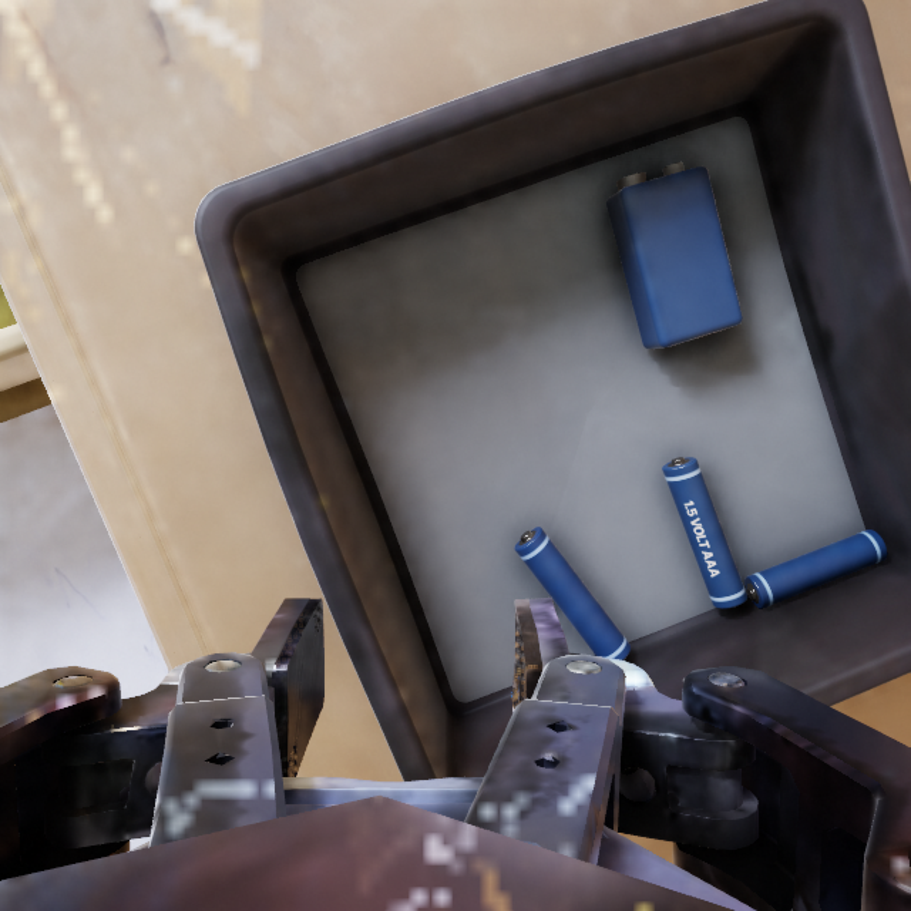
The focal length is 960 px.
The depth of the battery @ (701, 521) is 27.7 cm.
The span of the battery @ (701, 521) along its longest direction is 4.7 cm.
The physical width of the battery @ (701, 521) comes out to 1.0 cm.
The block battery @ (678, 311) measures 2.9 cm across.
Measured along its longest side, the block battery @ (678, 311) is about 4.5 cm.
